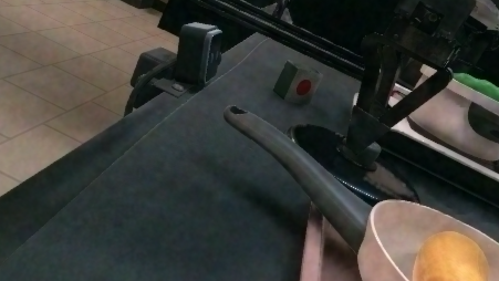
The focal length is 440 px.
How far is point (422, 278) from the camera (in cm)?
19.3
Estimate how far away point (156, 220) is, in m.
0.19
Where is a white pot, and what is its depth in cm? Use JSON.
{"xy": [470, 114], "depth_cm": 40.3}
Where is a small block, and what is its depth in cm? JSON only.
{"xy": [291, 85], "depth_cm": 44.5}
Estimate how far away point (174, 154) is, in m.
0.25
